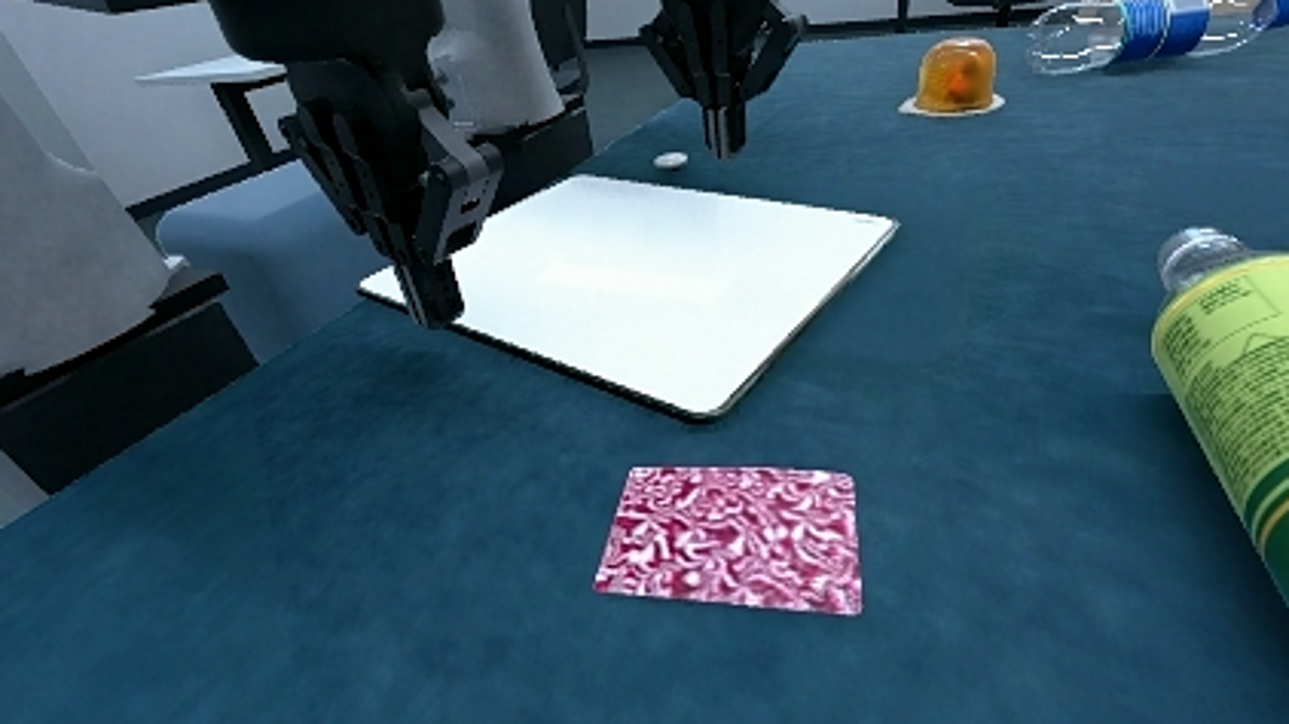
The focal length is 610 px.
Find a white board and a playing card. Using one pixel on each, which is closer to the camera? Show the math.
White board: at (533, 282), depth ≈ 38.0 cm
Playing card: at (722, 508), depth ≈ 21.9 cm
Comparison: 21.9 < 38.0
Answer: playing card
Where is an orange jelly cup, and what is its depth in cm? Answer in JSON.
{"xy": [969, 74], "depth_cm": 54.9}
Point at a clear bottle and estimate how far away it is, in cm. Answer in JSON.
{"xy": [1101, 25], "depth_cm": 58.5}
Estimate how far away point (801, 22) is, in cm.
38.9
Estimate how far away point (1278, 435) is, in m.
0.162
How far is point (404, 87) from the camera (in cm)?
21.3
